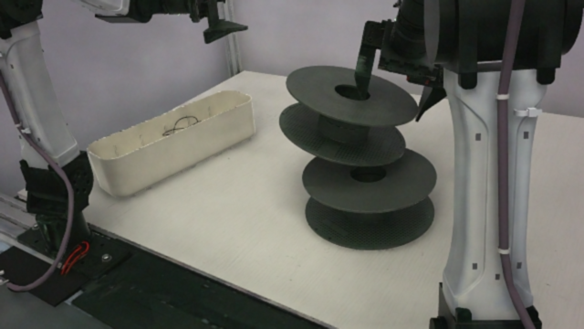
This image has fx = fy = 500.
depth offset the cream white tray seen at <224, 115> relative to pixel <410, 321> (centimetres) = 39.2
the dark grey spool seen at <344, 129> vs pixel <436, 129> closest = dark grey spool seen at <344, 129>
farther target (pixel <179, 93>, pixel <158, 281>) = pixel <179, 93>
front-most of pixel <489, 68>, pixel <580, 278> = pixel <489, 68>
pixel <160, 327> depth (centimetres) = 61.2
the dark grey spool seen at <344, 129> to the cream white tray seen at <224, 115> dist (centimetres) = 32.6
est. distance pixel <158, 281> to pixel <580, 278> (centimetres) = 55.0
